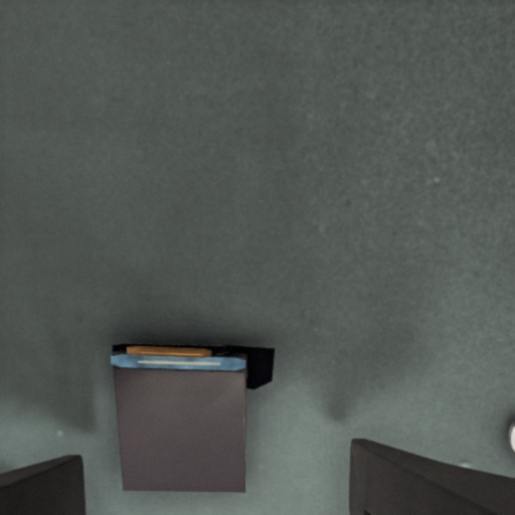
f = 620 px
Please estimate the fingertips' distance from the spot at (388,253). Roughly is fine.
5 centimeters
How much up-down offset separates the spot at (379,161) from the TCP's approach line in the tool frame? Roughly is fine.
up by 6 centimeters
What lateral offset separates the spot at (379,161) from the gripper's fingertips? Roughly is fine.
right by 3 centimeters
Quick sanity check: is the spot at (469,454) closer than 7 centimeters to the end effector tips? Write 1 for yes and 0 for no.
1
